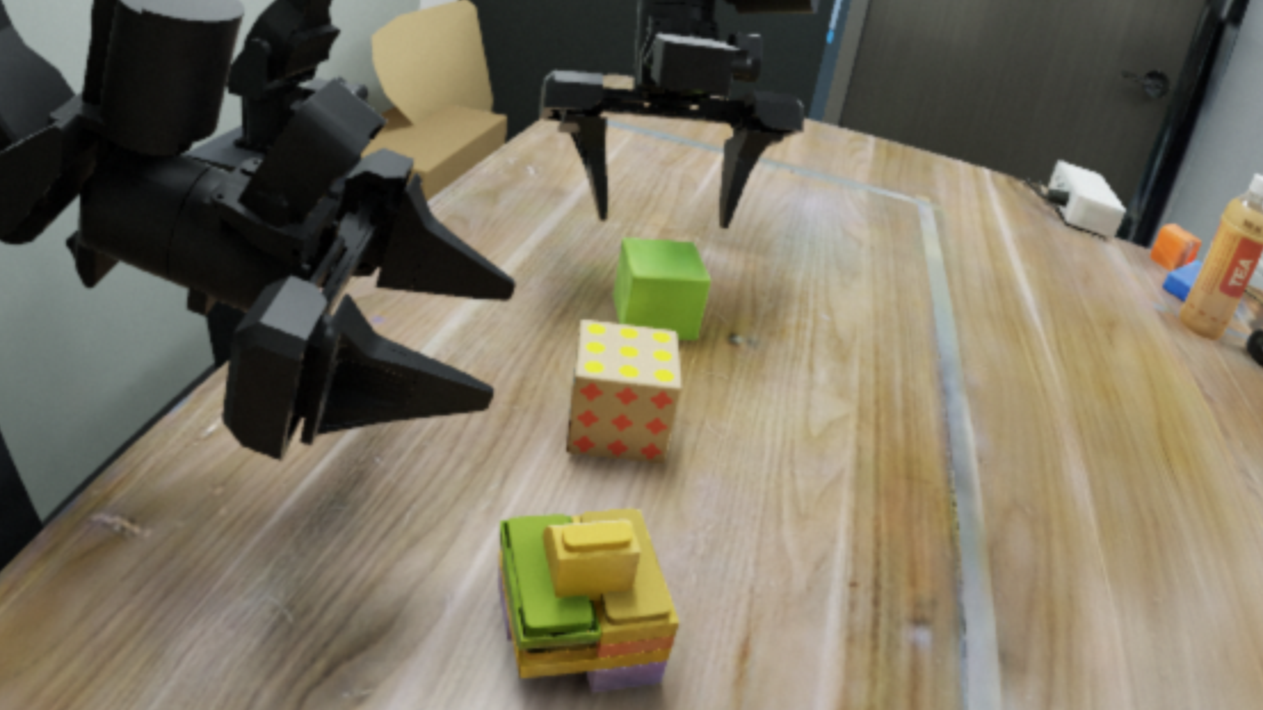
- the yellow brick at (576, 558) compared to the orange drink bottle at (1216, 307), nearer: The yellow brick
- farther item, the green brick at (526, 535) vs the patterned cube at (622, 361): The patterned cube
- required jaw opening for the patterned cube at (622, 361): 2 inches
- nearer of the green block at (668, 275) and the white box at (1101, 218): The green block
